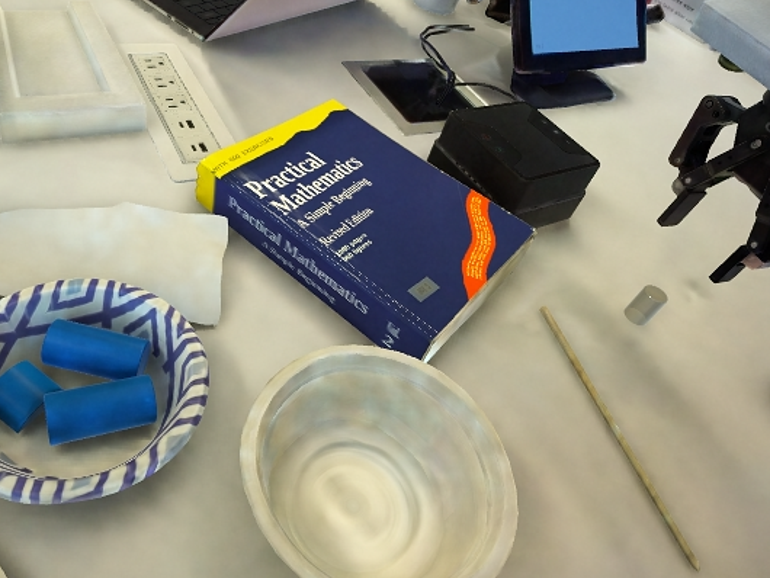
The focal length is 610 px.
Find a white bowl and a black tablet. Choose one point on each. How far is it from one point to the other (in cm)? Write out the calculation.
White bowl: pixel (408, 490), depth ≈ 38.4 cm
Black tablet: pixel (583, 6), depth ≈ 80.3 cm
Gap across the image ≈ 55.8 cm
Depth gap = 80.3 - 38.4 = 41.9 cm
Straight-line distance = √(gap across the image² + depth gap²) = √(55.8² + 41.9²) = 69.8 cm
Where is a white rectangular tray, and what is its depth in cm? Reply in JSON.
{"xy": [50, 73], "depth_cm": 59.4}
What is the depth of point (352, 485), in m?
0.378
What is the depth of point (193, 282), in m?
0.454
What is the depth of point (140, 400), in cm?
36.0
